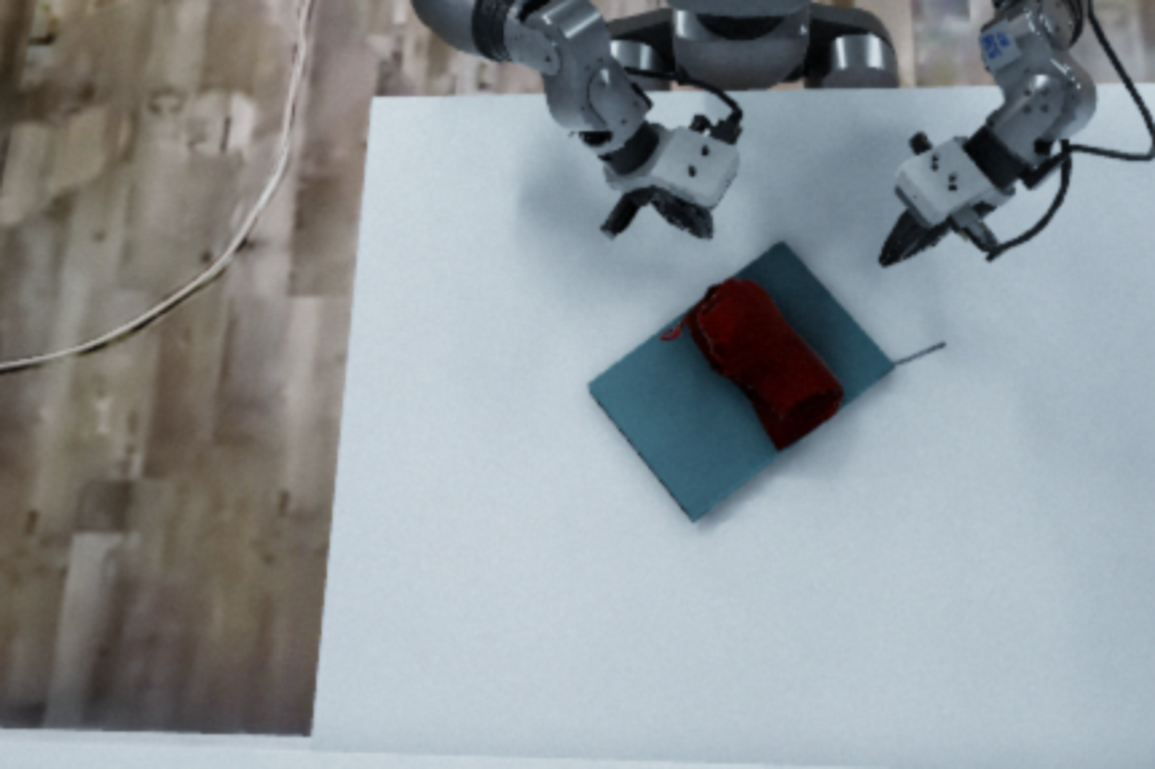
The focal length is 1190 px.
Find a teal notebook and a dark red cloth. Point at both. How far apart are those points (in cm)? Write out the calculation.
Teal notebook: pixel (706, 413), depth ≈ 100.3 cm
Dark red cloth: pixel (762, 368), depth ≈ 97.9 cm
Offset across the image ≈ 5.8 cm
Depth offset = 100.3 − 97.9 = 2.4 cm
Total distance = √(offset across the image² + depth offset²) = √(5.8² + 2.4²) = 6.3 cm
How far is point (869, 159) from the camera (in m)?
1.08
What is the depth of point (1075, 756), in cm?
91.1
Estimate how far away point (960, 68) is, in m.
1.95
